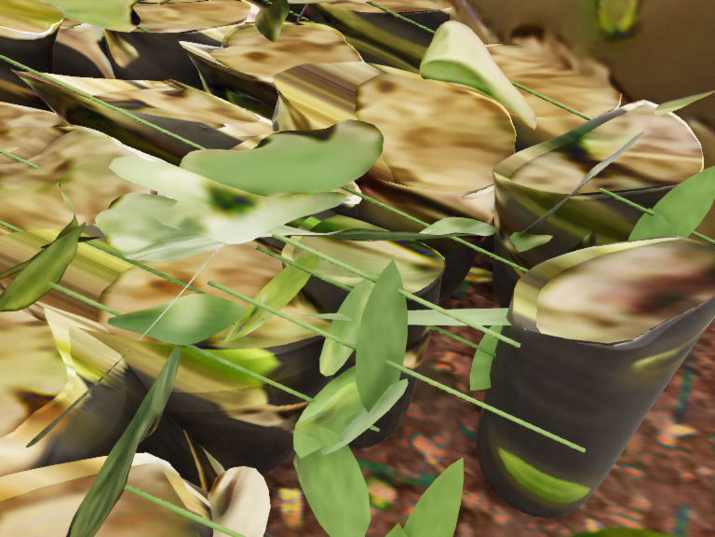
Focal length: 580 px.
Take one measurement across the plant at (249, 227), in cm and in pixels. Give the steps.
Physical size ≈ 19.1 cm
Edges: (110, 204), (445, 261)
Size in pixels = √((445 − 110)² + (261 − 204)²) = 340 px
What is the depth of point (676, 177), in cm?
42.0
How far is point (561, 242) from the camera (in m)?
0.423
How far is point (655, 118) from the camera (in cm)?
47.4
